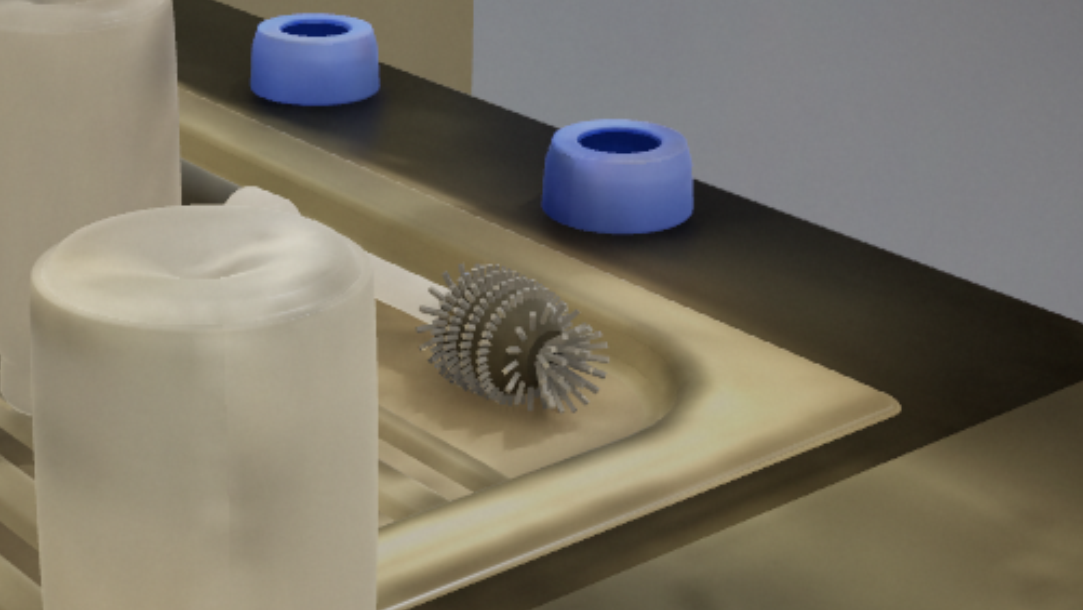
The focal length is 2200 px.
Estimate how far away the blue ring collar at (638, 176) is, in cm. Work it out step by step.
Real span ≈ 4.2 cm
Edge pixels: (544, 176), (691, 176)
Apparent span = 691 - 544 = 147 px
Depth = focal length × real span / apparent span = 2200 × 4.2 / 147 = 62.9 cm
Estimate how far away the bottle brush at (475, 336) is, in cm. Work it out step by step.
Real span ≈ 3.1 cm
Edge pixels: (456, 382), (505, 267)
Apparent span = √((505 - 456)² + (382 - 267)²) = 125 px
Depth = focal length × real span / apparent span = 2200 × 3.1 / 125 = 54.6 cm
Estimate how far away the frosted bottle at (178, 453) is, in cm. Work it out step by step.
Real span ≈ 5.2 cm
Edge pixels: (35, 453), (378, 453)
Apparent span = 378 - 35 = 343 px
Depth = focal length × real span / apparent span = 2200 × 5.2 / 343 = 33.4 cm
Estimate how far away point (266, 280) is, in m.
0.322
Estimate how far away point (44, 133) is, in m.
0.485
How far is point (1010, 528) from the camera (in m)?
0.467
